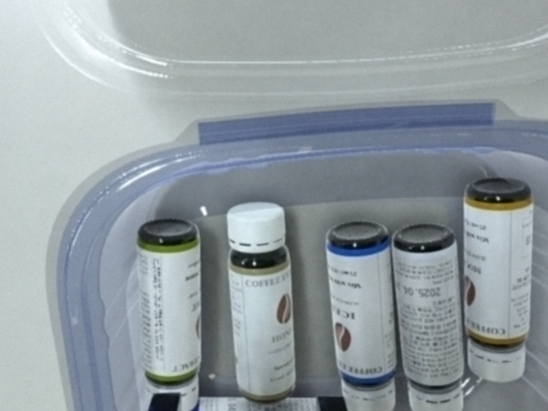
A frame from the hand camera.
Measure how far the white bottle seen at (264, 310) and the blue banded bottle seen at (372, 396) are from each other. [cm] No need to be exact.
6 cm
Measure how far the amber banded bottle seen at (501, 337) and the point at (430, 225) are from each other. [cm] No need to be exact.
5 cm
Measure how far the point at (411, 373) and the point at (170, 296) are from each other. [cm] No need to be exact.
10 cm
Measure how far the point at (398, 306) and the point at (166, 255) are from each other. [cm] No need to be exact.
9 cm
